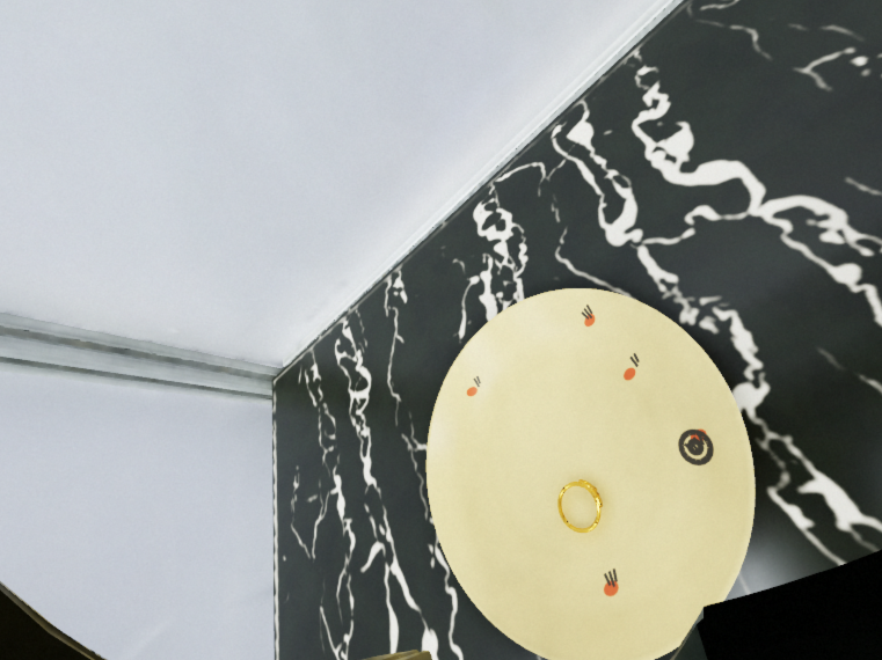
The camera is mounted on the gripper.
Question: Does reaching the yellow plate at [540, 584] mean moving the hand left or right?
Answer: It's right for the yellow plate at [540, 584].

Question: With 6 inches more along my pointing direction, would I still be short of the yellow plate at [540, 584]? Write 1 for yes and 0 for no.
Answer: 0

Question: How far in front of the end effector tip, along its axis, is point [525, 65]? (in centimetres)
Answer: Around 19.9 centimetres forward.

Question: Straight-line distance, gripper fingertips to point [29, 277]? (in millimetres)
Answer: Something like 374 millimetres.

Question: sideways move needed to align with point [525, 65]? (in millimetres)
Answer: About 28 millimetres right.

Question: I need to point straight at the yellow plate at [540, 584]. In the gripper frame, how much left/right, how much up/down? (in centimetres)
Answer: Shift 2.7 centimetres right and 5.5 centimetres down.

